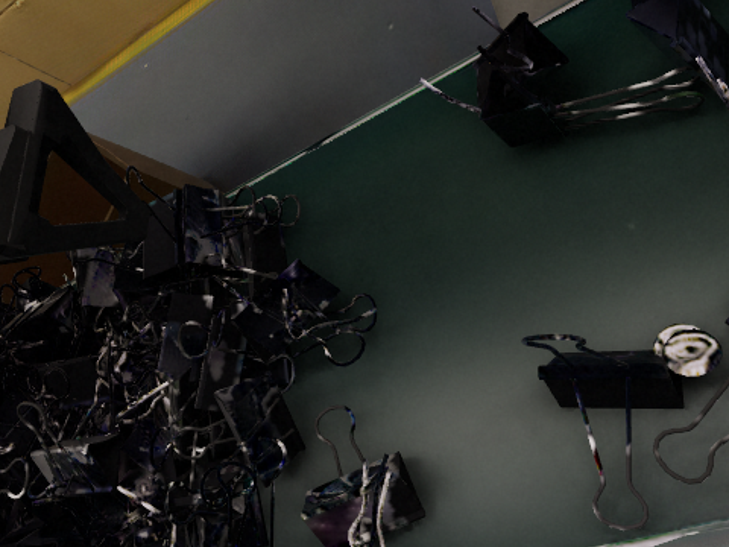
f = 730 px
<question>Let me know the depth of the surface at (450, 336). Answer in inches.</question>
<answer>14.7</answer>
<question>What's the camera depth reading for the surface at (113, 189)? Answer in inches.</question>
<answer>11.9</answer>
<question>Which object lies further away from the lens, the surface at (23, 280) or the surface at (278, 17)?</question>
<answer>surface at (278, 17)</answer>
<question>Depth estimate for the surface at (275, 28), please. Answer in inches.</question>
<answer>63.1</answer>
